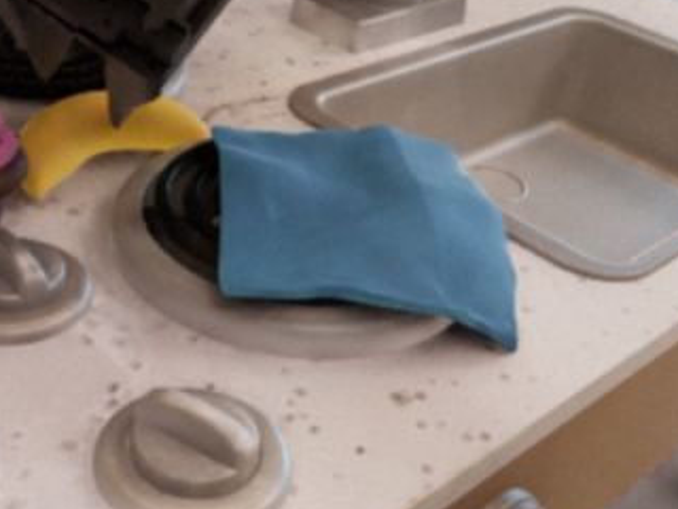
What's the depth of the point at (507, 327) in this frame? 36.6cm
What's the depth of the stove knob @ (164, 435) in this frame? 29.6cm
What's the depth of the point at (259, 75) in this frame? 52.7cm
What's the depth of the blue cloth @ (414, 240) in this frame? 36.7cm
What's the depth of the point at (549, 389) in this frame? 35.8cm
What's the depth of the point at (217, 247) in this frame? 36.2cm
Which is farther from the spot the photo was taken from, the point at (422, 96) or the point at (649, 325)? The point at (422, 96)
I'm wondering how far the stove knob @ (164, 435) is from the blue cloth @ (414, 240). 11.4cm
